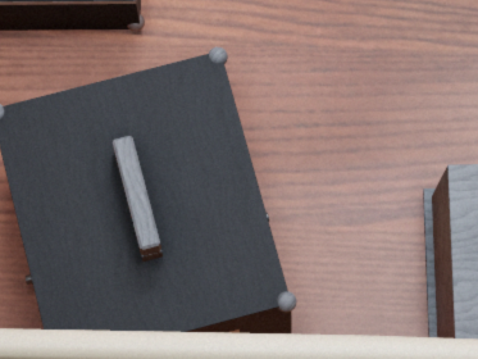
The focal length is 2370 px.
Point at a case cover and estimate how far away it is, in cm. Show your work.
Position in the image: (103, 191)
Edge pixels: (24, 248), (259, 188)
Span in the image = √((259 − 24)² + (248 − 188)²) = 243 px
Physical span ≈ 14.0 cm
Distance from the camera = focal length × physical span ÷ span in the image = 2370 × 14.0 ÷ 243 = 136.5 cm
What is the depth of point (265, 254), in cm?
136.3
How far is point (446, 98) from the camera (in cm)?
150.9
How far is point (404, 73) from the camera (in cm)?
151.5
